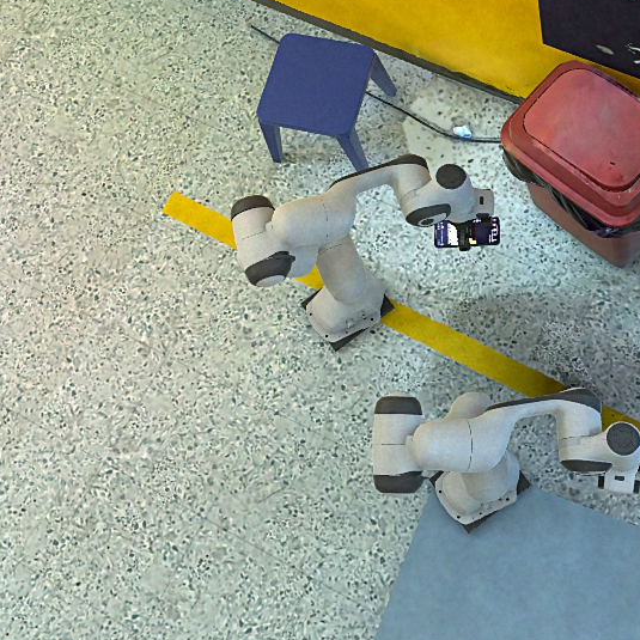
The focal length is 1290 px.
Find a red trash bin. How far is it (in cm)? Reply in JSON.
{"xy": [632, 138], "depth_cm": 304.7}
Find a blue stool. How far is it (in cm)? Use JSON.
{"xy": [324, 91], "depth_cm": 353.4}
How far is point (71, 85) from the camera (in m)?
4.02
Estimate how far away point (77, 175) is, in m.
3.89
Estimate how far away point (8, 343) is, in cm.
371.2
